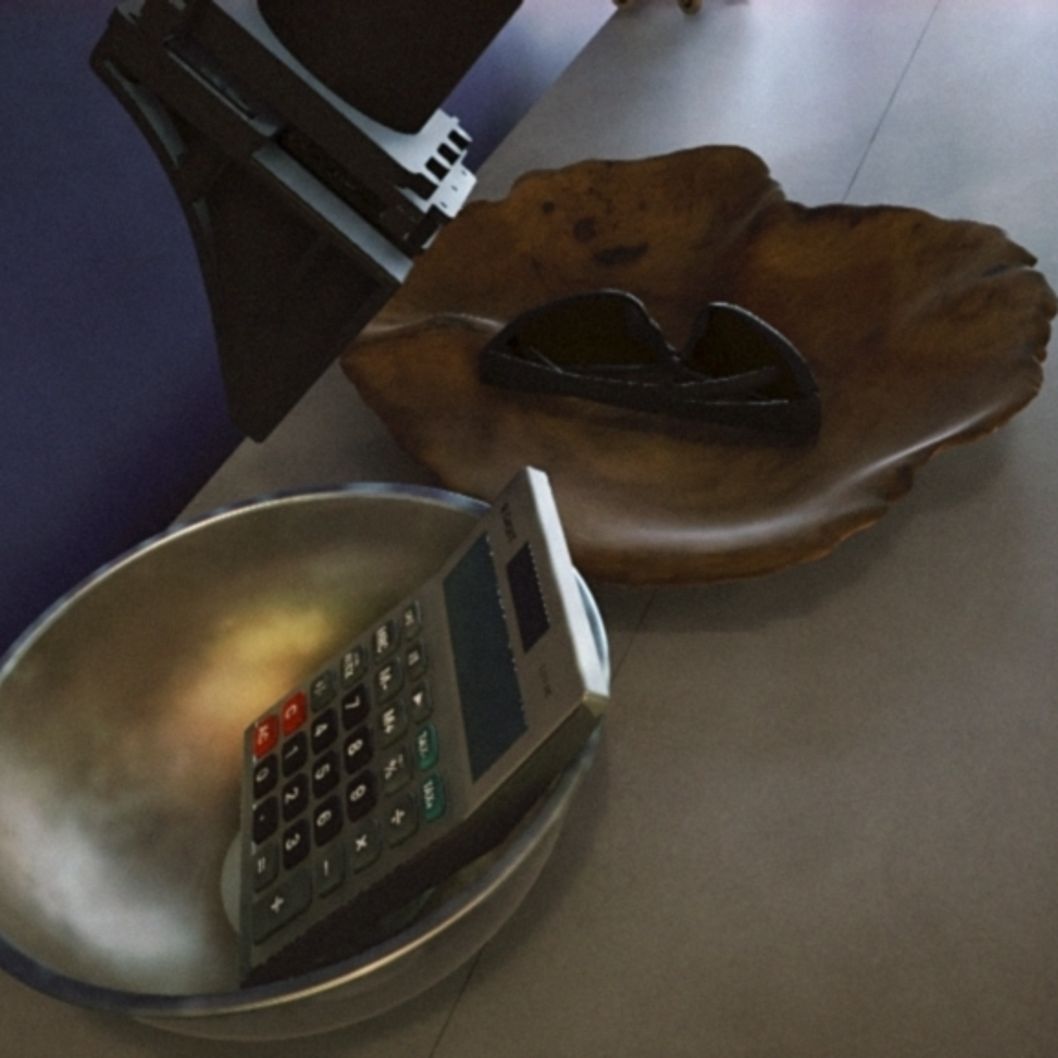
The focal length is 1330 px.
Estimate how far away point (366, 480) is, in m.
0.579
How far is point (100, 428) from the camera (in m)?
0.580
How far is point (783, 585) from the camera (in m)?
0.470
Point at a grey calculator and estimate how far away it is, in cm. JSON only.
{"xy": [351, 772], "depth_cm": 38.6}
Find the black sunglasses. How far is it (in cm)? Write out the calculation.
Location: (785, 392)
Edge pixels: (501, 330), (815, 378)
Size in pixels = √((815 − 501)² + (378 − 330)²) = 318 px
Real size ≈ 12.7 cm
Depth = focal length × real size / size in pixels = 1330 × 12.7 / 318 = 53.1 cm
